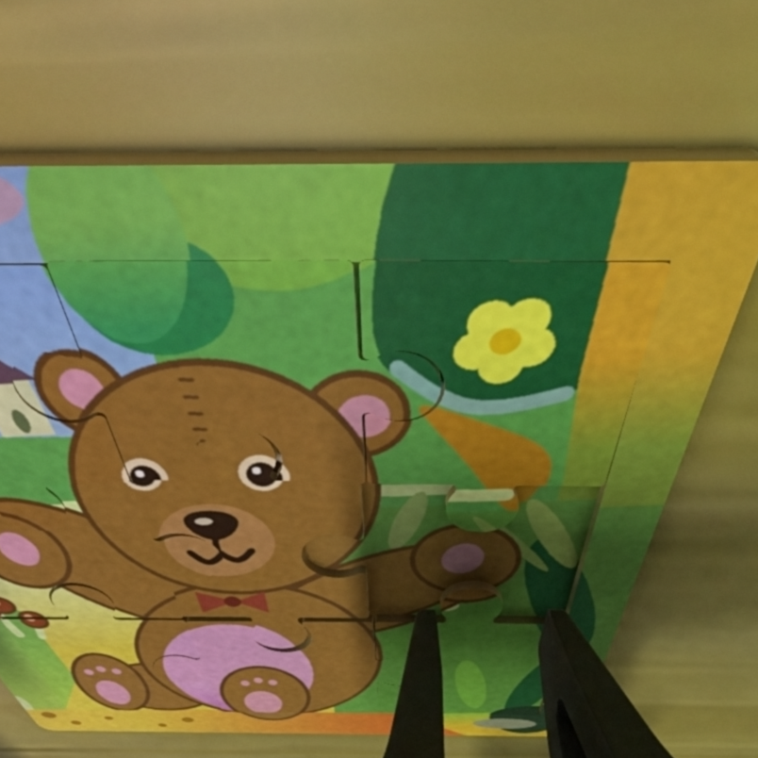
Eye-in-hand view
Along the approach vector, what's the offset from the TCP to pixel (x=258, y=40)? 1.5 centimeters
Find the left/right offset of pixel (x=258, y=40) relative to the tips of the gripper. 3.4 centimeters left
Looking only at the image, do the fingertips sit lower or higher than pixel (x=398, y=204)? lower
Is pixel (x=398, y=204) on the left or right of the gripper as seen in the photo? left
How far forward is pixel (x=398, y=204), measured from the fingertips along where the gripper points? 0.9 centimeters
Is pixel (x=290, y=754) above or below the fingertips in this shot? below
